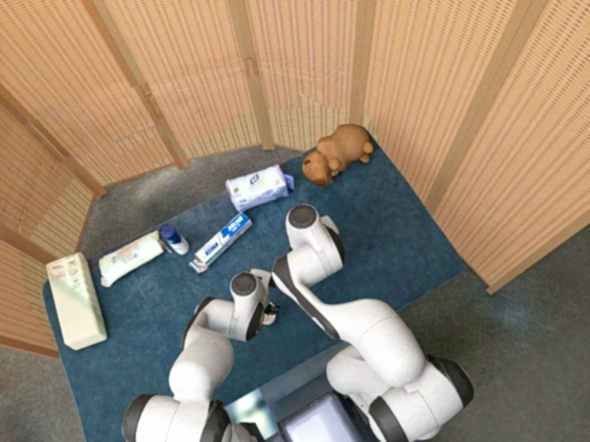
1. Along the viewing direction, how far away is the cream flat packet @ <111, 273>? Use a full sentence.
The cream flat packet @ <111, 273> sits 5.9 ft from the camera.
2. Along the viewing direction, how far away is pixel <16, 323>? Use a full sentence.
Pixel <16, 323> sits 6.3 ft from the camera.
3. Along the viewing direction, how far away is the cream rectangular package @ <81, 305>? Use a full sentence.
The cream rectangular package @ <81, 305> sits 5.6 ft from the camera.
